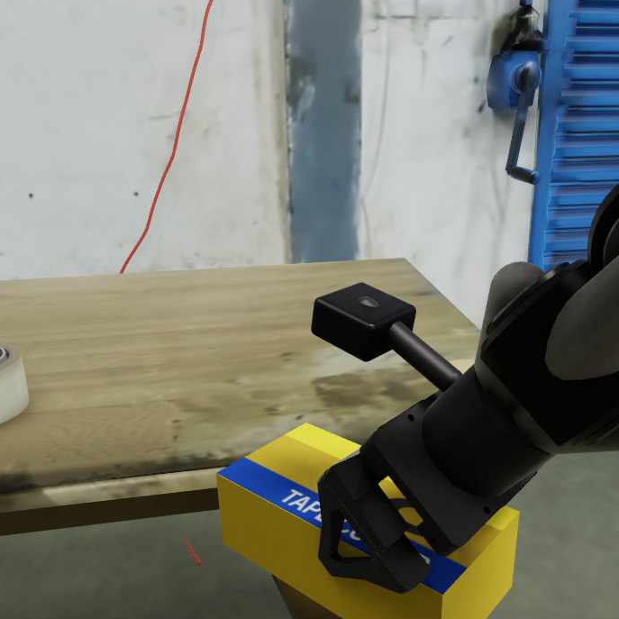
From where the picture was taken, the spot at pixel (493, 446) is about 28.0 cm away.
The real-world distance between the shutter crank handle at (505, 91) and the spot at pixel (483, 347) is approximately 161.5 cm.
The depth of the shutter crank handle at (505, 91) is 167.9 cm.
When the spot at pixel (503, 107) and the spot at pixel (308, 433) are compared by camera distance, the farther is the spot at pixel (503, 107).
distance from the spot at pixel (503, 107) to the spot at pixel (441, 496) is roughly 164.9 cm
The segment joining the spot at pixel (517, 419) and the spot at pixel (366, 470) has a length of 7.7 cm.
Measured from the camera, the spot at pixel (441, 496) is 29.4 cm away.
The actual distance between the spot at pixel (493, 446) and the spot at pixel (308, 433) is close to 19.8 cm.
